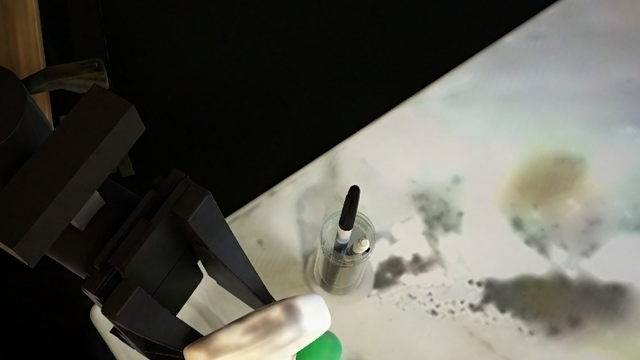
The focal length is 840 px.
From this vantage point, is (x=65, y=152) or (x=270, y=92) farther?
(x=270, y=92)

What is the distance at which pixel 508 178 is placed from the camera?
2.681ft

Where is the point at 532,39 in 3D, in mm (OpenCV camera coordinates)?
(225, -149, 883)

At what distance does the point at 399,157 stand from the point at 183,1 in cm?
135.5

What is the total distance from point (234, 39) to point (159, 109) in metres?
0.25

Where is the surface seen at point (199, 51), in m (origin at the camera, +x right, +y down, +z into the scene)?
(-0.286, -0.304, 1.981)

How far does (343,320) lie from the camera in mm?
749

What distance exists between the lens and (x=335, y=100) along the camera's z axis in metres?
1.94

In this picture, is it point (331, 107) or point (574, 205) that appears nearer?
point (574, 205)

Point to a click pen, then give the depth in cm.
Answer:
[356, 247], 63.8 cm

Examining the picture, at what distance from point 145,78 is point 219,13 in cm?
24.8

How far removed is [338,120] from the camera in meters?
1.91

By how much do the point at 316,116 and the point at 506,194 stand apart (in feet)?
3.72

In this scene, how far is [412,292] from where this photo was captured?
0.76 m

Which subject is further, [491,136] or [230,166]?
[230,166]

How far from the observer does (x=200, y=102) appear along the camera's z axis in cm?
192.1

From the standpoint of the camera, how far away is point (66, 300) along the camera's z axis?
1.71m

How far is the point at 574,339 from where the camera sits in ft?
2.46
